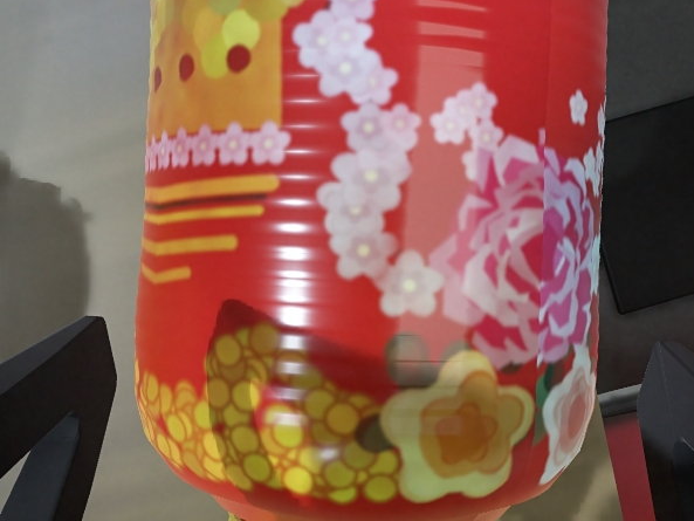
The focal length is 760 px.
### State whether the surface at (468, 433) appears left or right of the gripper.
right

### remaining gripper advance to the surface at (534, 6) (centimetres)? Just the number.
5.4

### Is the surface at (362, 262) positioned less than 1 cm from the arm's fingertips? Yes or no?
no

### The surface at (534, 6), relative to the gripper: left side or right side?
right

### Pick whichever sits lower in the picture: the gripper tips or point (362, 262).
the gripper tips

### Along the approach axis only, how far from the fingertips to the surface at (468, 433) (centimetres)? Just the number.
0.6

